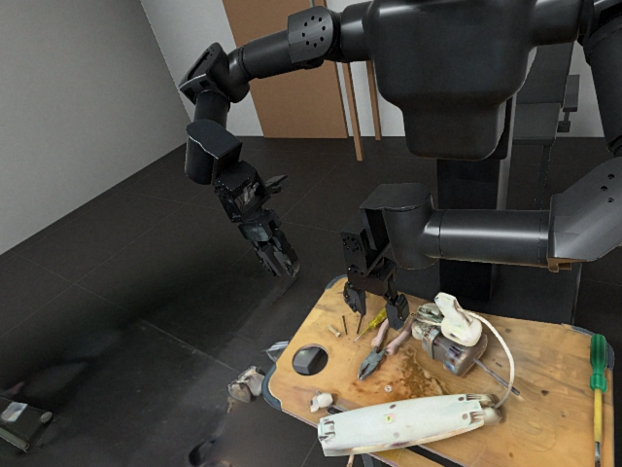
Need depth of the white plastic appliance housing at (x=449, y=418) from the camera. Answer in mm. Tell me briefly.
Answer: About 599 millimetres.
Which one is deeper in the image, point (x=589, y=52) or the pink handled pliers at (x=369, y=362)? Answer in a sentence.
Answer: My answer is the pink handled pliers at (x=369, y=362).
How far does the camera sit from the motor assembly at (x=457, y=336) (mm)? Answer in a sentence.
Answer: The depth is 654 millimetres.
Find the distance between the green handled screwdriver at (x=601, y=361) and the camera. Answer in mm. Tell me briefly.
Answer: Somewhere near 639 millimetres.
